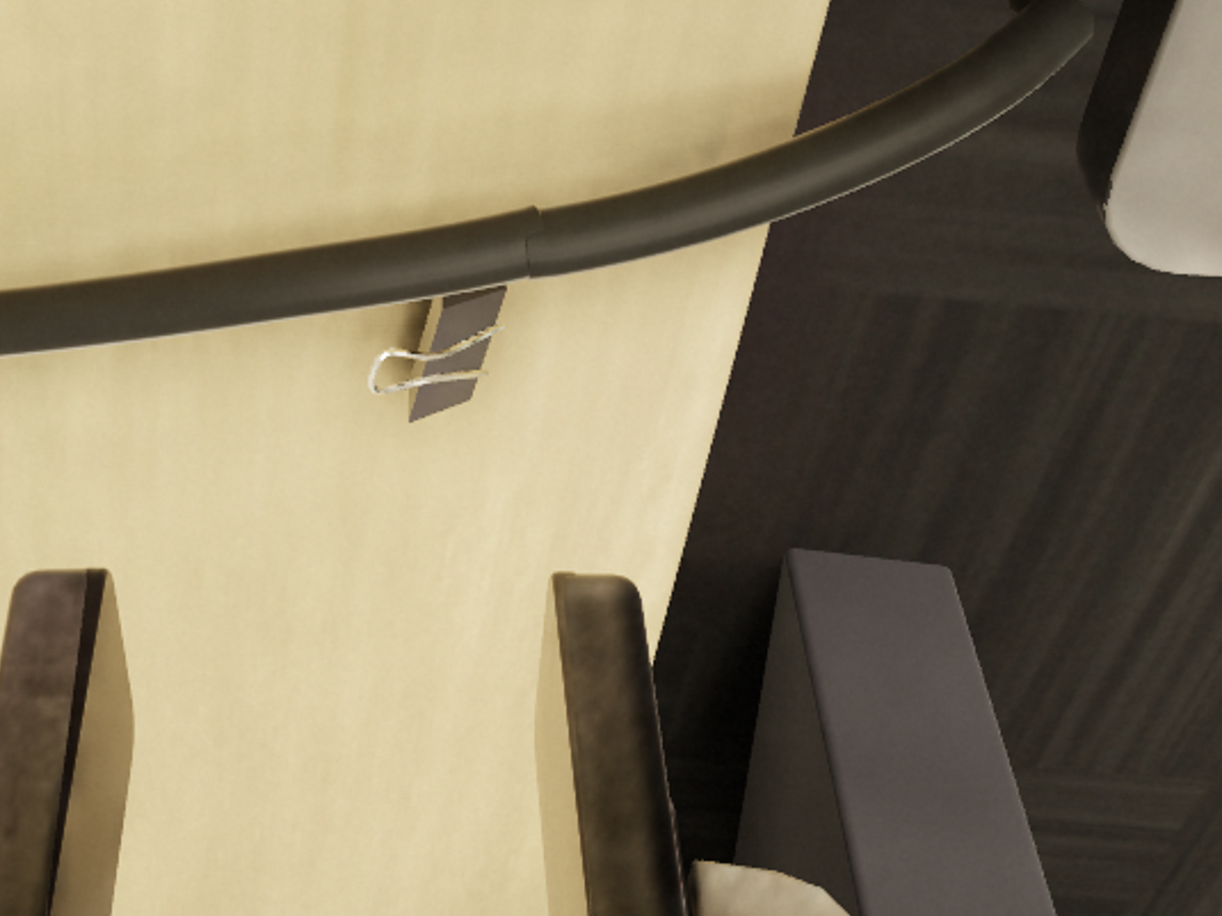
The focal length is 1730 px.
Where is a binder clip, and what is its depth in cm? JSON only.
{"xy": [453, 352], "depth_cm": 22.0}
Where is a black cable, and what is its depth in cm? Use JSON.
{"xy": [690, 211], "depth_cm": 19.4}
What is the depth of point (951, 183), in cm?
114.7
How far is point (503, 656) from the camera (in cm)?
27.0
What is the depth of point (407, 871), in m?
0.31
